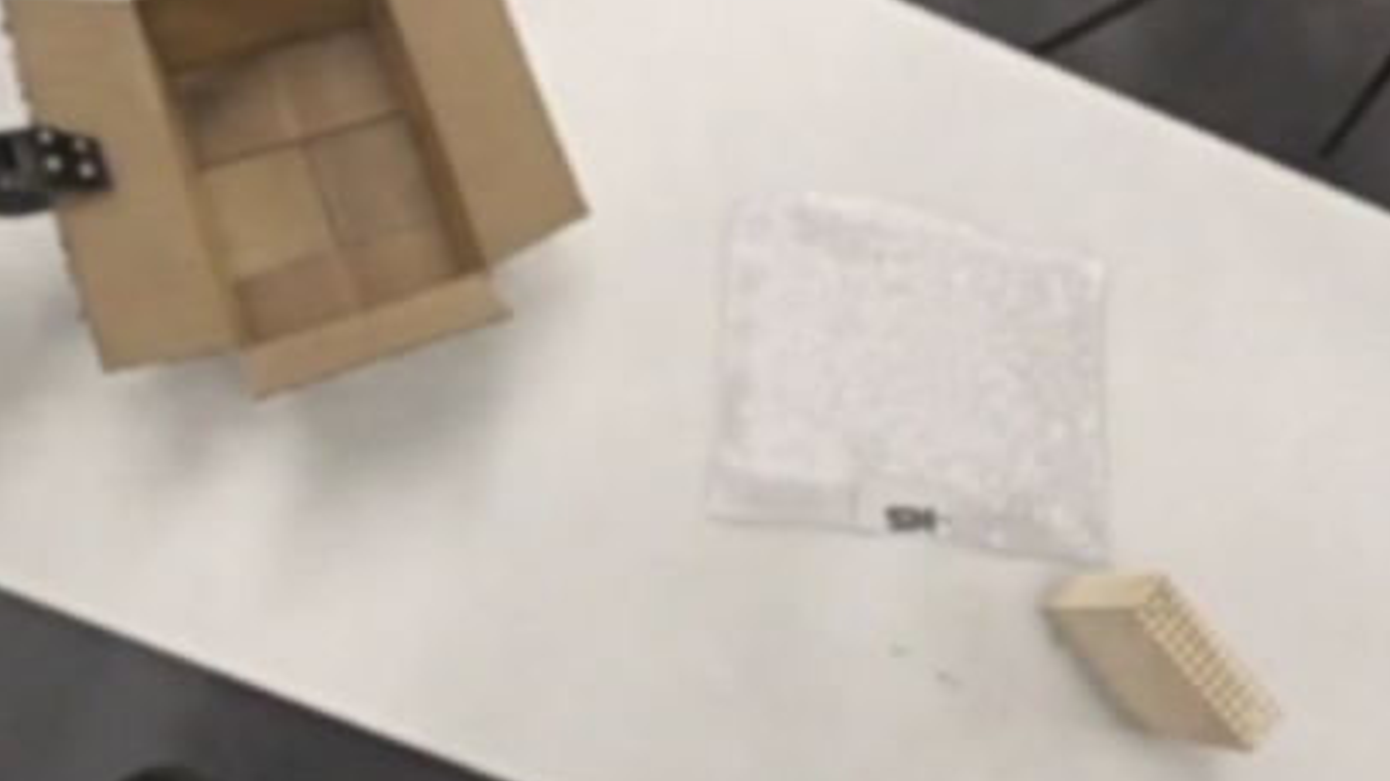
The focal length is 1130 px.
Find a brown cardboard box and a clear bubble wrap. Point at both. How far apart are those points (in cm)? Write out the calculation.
Brown cardboard box: pixel (337, 135), depth ≈ 73.3 cm
Clear bubble wrap: pixel (837, 378), depth ≈ 74.6 cm
Difference in the image plane ≈ 36.4 cm
Depth difference = 74.6 - 73.3 = 1.3 cm
Total distance = √(difference in the image plane² + depth difference²) = √(36.4² + 1.3²) = 36.4 cm
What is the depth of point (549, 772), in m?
0.641
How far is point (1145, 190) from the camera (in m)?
0.845
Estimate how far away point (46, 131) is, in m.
0.541
